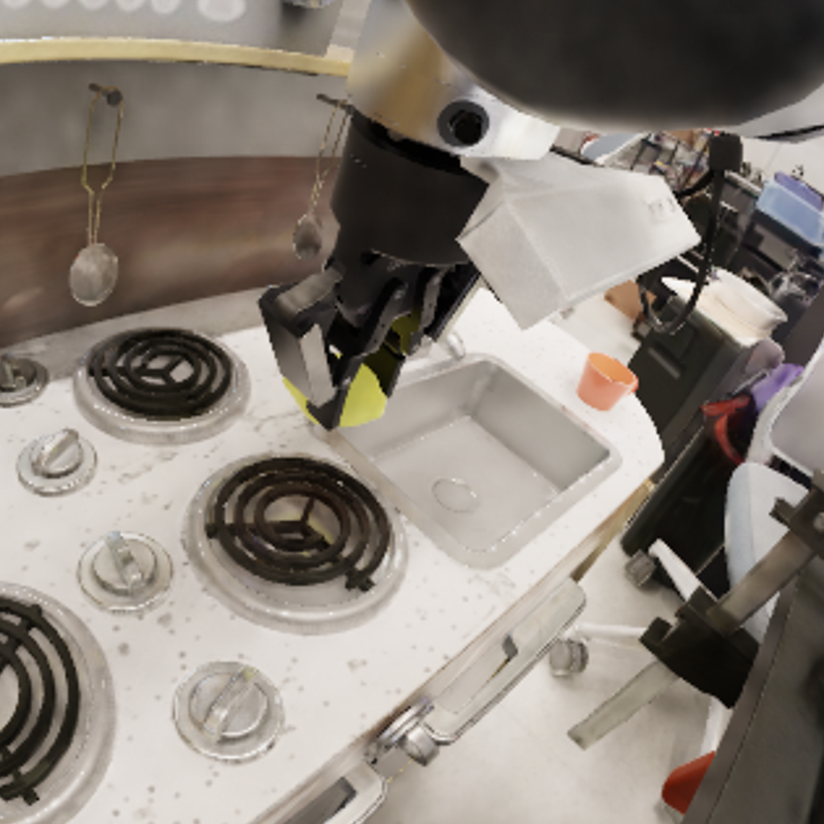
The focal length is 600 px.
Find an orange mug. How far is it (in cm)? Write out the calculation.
Location: (600, 380)
Opposite edges: (583, 362), (621, 400)
Size in the image = sqrt((621 - 583)^2 + (400 - 362)^2) = 54 px
Real size ≈ 5.3 cm
Distance from the camera = focal length * real size / size in the image = 600 * 5.3 / 54 = 58.9 cm
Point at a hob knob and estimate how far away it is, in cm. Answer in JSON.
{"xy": [132, 571], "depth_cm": 26.7}
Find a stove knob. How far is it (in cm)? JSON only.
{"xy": [234, 704], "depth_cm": 24.1}
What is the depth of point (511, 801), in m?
0.828
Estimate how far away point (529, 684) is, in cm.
100.7
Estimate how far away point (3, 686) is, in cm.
20.9
